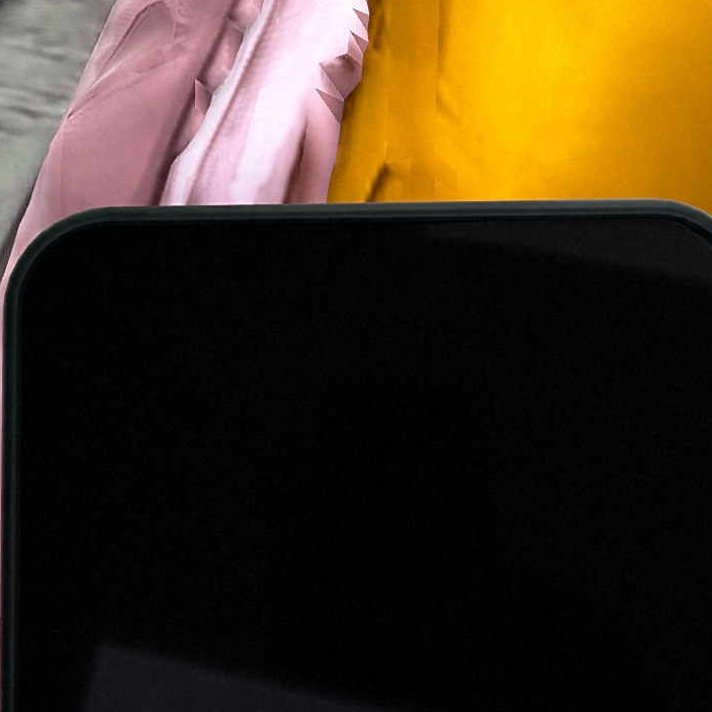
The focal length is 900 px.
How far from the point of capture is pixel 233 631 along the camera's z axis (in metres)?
0.089

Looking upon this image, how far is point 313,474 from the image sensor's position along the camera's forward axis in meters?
0.090

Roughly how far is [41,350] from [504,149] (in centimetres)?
15.7

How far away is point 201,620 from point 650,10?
181 millimetres

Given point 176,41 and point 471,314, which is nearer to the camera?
point 471,314

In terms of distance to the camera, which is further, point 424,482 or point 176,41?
point 176,41

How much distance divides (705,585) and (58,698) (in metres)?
0.065

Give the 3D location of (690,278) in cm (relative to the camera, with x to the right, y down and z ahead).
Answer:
(3.4, -0.8, 9.1)

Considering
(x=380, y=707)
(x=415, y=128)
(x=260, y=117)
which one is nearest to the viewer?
(x=380, y=707)

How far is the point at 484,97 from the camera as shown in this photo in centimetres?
22.5

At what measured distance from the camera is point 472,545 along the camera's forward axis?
0.291 feet

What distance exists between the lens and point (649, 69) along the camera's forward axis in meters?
0.212

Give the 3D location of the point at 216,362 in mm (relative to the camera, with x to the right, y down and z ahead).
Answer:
(-14, 1, 92)

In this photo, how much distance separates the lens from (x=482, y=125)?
225 mm

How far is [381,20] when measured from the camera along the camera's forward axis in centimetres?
21.3

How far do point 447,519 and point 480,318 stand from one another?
21 mm

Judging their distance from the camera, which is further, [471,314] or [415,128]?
[415,128]

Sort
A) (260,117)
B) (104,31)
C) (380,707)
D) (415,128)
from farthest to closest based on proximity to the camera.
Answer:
(104,31), (415,128), (260,117), (380,707)

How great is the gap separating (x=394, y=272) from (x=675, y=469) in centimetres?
3.4

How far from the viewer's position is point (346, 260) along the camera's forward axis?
0.303 feet

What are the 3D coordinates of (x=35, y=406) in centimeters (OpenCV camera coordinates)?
(-3.2, 0.5, 9.2)

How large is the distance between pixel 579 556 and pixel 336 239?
0.040m

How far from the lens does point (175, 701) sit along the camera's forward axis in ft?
0.290
